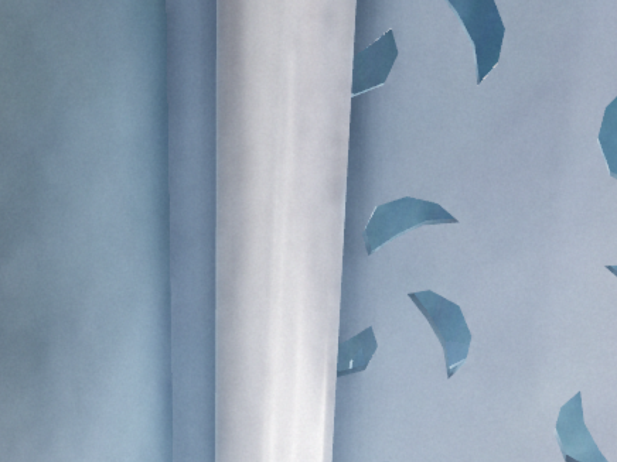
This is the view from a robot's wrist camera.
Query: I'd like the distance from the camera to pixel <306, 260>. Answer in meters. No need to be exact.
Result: 0.11 meters
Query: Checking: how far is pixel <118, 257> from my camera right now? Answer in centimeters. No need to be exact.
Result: 12 centimeters
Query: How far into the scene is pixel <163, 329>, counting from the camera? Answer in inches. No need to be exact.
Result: 5 inches
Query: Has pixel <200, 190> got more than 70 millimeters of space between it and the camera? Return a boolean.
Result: true
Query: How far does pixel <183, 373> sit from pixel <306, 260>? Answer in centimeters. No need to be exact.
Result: 4 centimeters
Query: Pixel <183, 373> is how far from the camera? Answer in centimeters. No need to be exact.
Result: 14 centimeters
